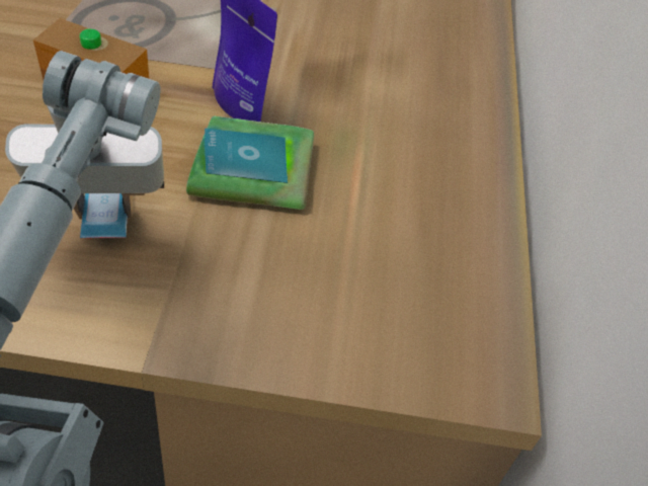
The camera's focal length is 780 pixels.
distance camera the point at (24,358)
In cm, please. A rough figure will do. 88cm or so.
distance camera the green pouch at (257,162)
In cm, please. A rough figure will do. 106cm or so.
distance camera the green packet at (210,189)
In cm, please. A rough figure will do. 104cm or so.
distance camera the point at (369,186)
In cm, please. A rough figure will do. 110cm or so.
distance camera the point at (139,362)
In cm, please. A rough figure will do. 88cm or so.
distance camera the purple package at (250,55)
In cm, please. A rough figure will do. 110cm or so.
